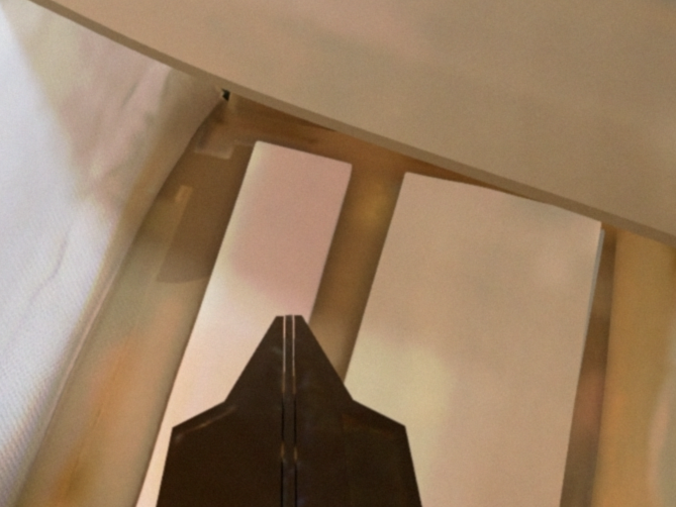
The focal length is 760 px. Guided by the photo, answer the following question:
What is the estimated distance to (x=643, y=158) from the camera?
199mm

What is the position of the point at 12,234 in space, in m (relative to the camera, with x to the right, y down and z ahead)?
(-0.122, -0.007, 0.277)

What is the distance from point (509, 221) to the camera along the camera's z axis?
1.198 feet

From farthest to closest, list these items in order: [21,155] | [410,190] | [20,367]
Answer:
[410,190] → [20,367] → [21,155]

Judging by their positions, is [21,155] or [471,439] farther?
[471,439]

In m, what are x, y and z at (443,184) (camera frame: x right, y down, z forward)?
(0.051, -0.034, 0.374)

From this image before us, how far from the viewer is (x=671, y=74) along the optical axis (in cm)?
21.6

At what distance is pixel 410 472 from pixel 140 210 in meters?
0.325

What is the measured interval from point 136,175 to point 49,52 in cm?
11.8

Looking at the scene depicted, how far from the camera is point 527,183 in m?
0.189

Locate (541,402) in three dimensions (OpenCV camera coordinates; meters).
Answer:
(0.087, 0.064, 0.330)

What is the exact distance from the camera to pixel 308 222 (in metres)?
0.369

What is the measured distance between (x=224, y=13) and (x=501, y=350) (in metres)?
0.198

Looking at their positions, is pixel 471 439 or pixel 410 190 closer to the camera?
pixel 471 439

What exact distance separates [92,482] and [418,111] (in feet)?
0.750

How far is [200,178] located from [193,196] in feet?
0.036

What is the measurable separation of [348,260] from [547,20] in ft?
0.585

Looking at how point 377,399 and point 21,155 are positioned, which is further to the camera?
point 377,399

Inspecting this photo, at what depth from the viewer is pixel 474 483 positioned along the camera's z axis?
31.6 centimetres

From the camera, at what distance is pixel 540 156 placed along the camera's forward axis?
0.640 ft

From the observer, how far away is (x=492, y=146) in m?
0.195

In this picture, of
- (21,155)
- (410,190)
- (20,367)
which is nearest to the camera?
(21,155)

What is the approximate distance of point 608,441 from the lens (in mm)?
338
